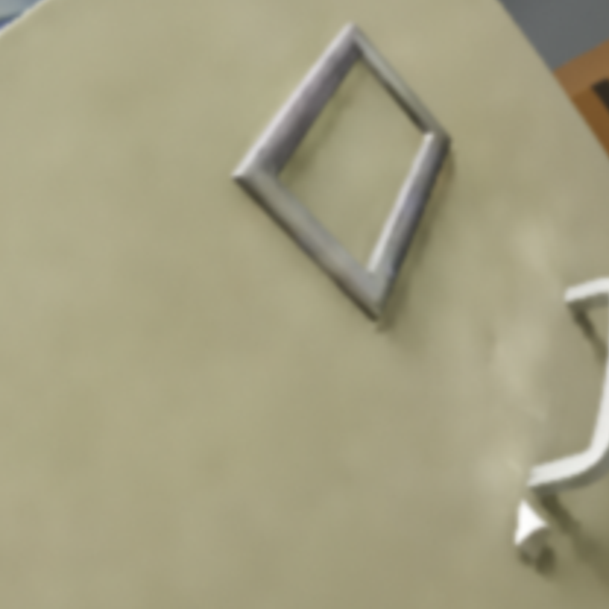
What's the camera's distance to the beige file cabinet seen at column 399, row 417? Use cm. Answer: 19.7 centimetres
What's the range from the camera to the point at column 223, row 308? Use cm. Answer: 16.7 centimetres
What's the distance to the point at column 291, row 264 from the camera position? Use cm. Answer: 18.5 centimetres
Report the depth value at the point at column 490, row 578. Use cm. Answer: 20.4 centimetres
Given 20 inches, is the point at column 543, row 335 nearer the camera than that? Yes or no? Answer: Yes
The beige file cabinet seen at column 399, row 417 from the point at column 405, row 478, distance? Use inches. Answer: 0.7 inches
